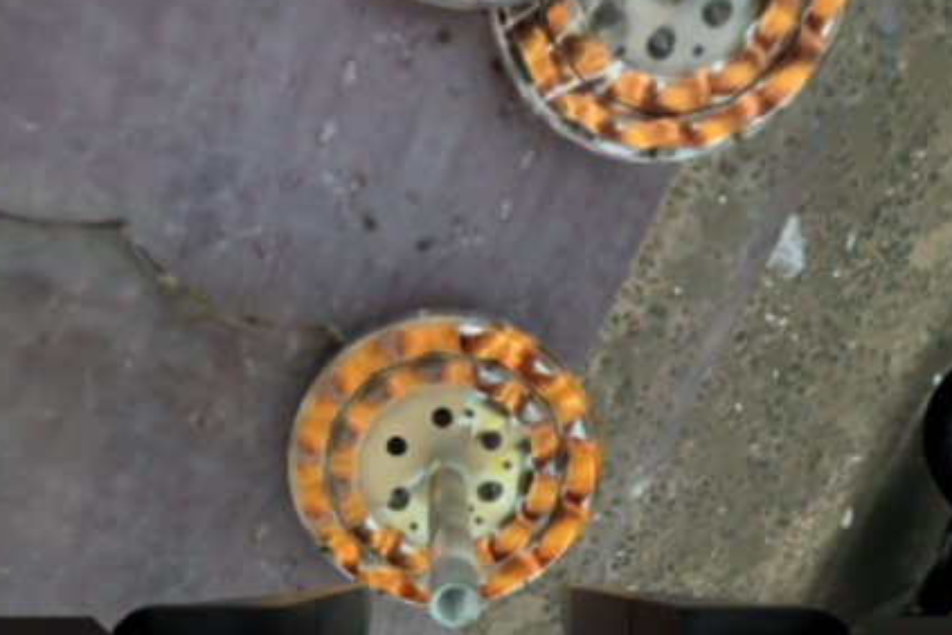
**Question:** would the motor stator at pixel x=448, y=354 be more than 3 inches across
(Y/N)
**Answer:** Y

**Question:** What is the distance between the camera and the motor stator at pixel x=448, y=354 in inches? Use a full sentence.
**Answer:** Relative to the camera, the motor stator at pixel x=448, y=354 sits at a depth of 10.0 inches.

